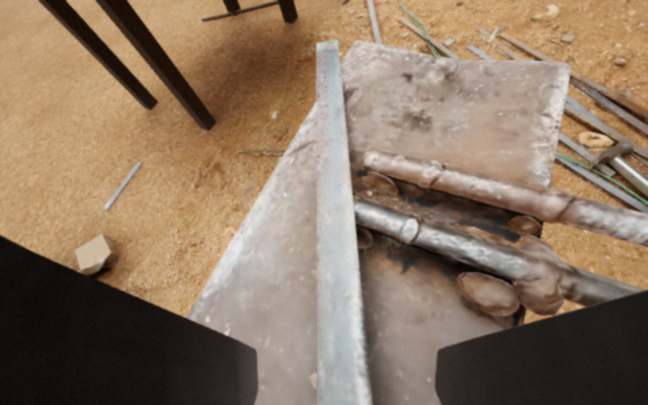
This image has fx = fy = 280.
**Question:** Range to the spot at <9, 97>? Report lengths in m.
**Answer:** The spot at <9, 97> sits about 1.225 meters away.

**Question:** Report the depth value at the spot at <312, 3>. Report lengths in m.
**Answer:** It's roughly 1.066 meters from the lens.

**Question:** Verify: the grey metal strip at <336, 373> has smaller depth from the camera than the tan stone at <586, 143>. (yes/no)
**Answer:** Yes

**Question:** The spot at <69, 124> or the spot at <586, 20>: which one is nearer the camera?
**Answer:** The spot at <586, 20> is nearer the lens.

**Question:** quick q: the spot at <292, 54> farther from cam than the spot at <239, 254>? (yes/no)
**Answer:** Yes

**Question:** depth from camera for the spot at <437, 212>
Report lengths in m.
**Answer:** I'd say 0.152 meters.

